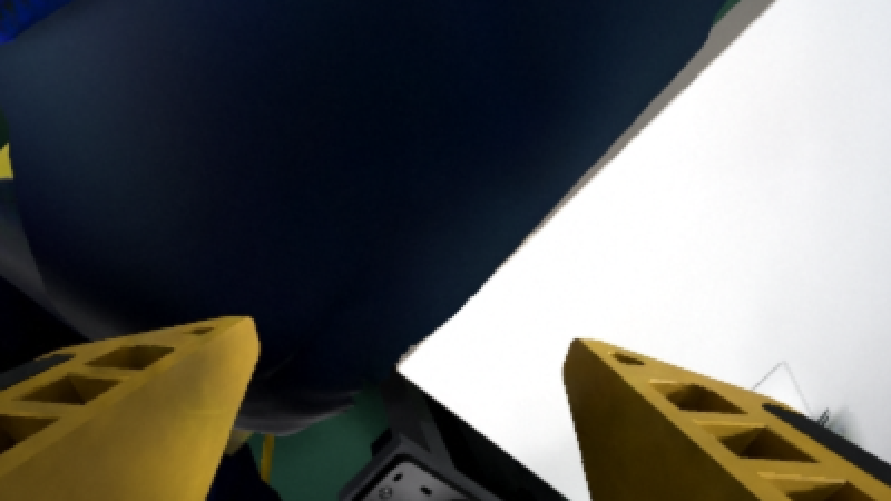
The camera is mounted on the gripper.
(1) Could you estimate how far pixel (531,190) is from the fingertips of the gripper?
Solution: That's about 20.2 centimetres.
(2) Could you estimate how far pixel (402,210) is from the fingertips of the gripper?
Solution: That's about 17.2 centimetres.
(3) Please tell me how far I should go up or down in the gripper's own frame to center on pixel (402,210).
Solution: It's 3.8 centimetres down in the gripper's frame.
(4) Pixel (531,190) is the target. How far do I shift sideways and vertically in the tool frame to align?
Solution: The gripper should go 8.0 centimetres right and 2.7 centimetres down.
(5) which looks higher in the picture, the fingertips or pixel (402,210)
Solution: In the picture, pixel (402,210) appears higher than the fingertips.
